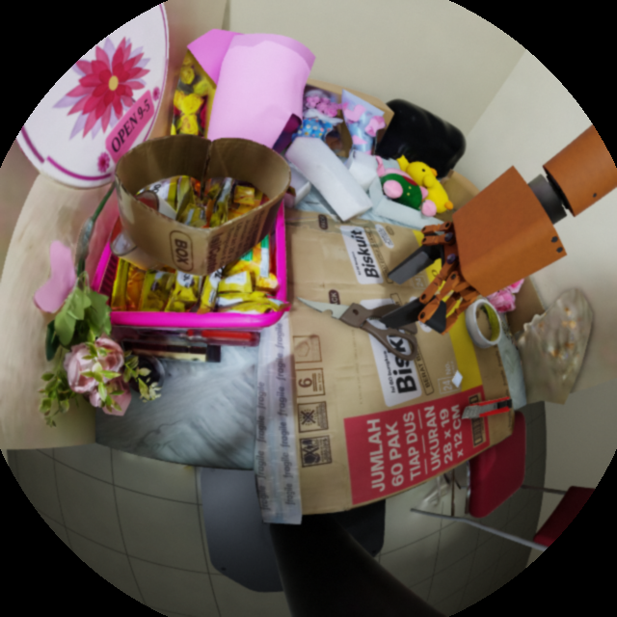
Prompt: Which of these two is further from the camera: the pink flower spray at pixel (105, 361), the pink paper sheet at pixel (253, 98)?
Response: the pink paper sheet

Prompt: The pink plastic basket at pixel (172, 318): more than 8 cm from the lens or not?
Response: yep

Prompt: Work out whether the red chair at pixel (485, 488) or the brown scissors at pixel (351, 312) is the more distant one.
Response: the red chair

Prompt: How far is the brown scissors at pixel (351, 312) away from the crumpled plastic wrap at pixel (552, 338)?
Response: 47.3 cm

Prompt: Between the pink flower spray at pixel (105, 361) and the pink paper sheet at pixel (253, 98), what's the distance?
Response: 38.7 cm

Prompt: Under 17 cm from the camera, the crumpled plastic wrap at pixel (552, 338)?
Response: nope

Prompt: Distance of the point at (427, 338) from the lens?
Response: 34.4 cm

